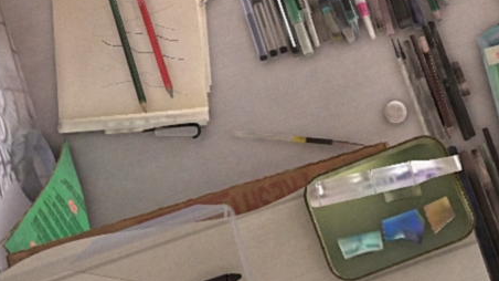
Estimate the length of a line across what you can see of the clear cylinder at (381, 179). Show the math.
True size ≈ 9.9 cm
Endpoints: (309, 196), (460, 162)
Size in the image = √((460 − 309)² + (196 − 162)²) = 155 px
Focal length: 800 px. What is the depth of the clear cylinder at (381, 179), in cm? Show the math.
Depth = focal length × true size ÷ size in the image = 800 × 9.9 ÷ 155 = 51.1 cm
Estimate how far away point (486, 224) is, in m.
0.687
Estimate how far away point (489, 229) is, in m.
0.685
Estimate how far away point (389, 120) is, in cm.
71.0
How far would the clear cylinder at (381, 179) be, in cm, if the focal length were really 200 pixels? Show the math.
Depth = focal length × true size ÷ size in the image = 200 × 9.9 ÷ 155 = 12.8 cm
